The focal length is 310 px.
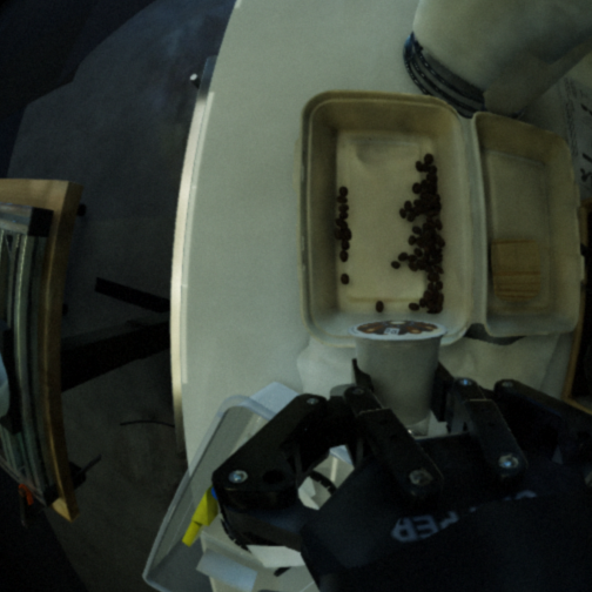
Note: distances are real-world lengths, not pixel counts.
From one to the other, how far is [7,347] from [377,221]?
0.507 meters

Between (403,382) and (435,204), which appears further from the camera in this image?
(435,204)

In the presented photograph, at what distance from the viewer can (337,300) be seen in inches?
11.77

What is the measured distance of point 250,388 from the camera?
31.6 cm

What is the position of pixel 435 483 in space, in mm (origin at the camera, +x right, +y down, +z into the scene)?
(32, 43, 56)

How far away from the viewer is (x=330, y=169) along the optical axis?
0.938 feet

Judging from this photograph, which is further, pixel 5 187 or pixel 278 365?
pixel 5 187

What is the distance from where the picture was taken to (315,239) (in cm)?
26.9

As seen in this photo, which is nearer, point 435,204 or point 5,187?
point 435,204

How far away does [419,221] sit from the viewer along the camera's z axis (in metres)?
0.283

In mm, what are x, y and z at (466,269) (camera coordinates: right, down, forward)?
(156, -27, 251)

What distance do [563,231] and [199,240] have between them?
40.3 centimetres

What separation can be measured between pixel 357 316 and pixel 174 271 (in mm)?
237

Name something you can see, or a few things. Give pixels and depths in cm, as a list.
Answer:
- wooden plaque (510, 266): 25.8 cm
- beige container (478, 188): 23.4 cm
- small cup (404, 347): 12.4 cm

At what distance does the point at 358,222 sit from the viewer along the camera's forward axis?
0.955 ft

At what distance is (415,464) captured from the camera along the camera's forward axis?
64 millimetres

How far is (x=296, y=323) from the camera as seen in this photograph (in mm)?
306

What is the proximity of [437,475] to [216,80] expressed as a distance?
0.413 m
